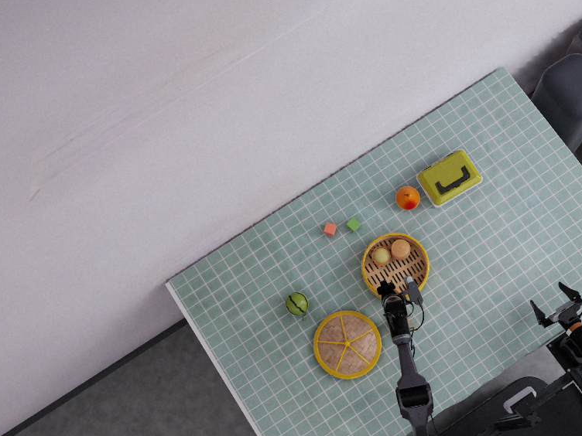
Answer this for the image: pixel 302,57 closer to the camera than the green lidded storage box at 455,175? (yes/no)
yes
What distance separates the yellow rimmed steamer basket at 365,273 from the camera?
The distance between the camera and the yellow rimmed steamer basket at 365,273 comes out to 3.08 m.
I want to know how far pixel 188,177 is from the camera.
The distance between the camera and pixel 188,177 comes out to 2.44 m.
